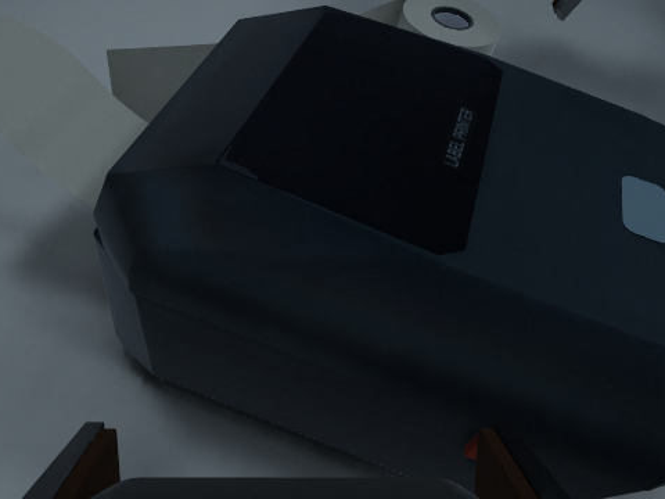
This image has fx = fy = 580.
Query: Tell me if the spot at pixel x=392, y=437 is nearer to the camera than 11 cm.
Result: no
Query: Tell me if the spot at pixel x=571, y=157 is nearer to the camera than 9 cm.
Result: no
Query: Tell me if the spot at pixel x=500, y=10 is nearer to the camera than 130 cm.
Result: yes
